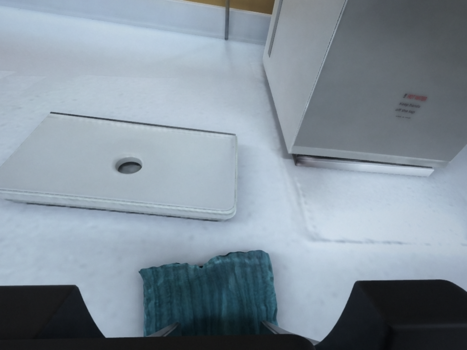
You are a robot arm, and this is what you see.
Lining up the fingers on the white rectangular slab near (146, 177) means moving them 2.3 in to the left and 1.9 in up.
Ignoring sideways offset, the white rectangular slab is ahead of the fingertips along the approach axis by 3.8 in.
